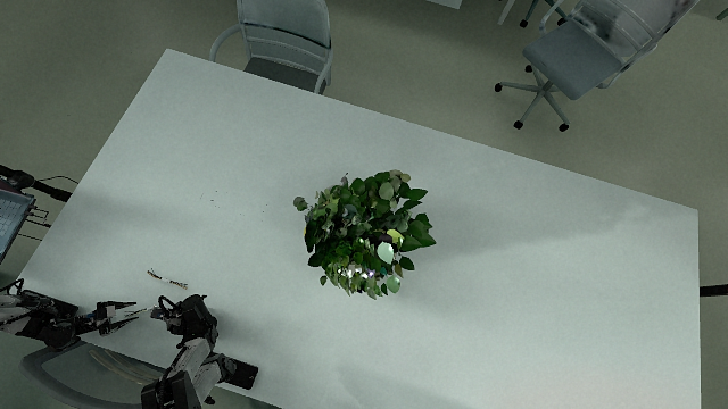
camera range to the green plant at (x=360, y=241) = 96.0 cm
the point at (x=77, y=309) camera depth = 108.4 cm
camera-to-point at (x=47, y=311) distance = 92.9 cm
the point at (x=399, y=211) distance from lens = 101.6 cm
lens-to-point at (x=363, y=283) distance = 97.0 cm
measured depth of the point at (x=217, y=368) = 91.3 cm
